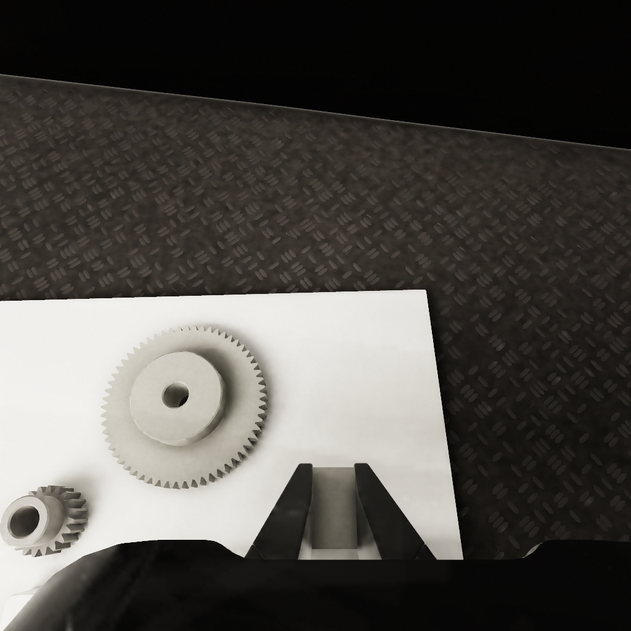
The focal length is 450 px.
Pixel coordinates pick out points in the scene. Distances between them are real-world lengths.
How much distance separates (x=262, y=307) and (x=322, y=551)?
100 millimetres

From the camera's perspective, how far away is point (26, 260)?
21.7 centimetres

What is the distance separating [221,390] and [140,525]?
0.058 metres

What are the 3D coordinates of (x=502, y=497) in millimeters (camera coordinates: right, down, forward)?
(72, 71, 176)

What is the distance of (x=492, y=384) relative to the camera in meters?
0.193

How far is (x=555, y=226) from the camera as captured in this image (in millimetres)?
223

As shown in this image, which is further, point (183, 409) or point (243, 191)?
point (243, 191)

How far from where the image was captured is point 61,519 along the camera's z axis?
0.156 m

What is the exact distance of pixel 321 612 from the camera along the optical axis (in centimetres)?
2.2

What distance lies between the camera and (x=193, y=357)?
17.0cm

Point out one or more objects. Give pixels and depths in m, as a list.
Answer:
- large gray gear [209,414]: 0.162 m
- small gray gear [61,514]: 0.156 m
- gray rectangular block [342,531]: 0.123 m

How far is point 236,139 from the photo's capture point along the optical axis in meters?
0.245

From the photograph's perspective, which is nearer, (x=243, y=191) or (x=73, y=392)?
(x=73, y=392)

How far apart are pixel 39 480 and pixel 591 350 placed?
0.232 m

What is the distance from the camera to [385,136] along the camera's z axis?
24.5 centimetres

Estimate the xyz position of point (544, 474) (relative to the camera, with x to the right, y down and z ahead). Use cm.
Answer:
(9.0, 6.3, 17.9)

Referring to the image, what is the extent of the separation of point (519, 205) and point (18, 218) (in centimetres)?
25.1

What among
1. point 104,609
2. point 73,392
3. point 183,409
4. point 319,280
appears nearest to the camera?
point 104,609
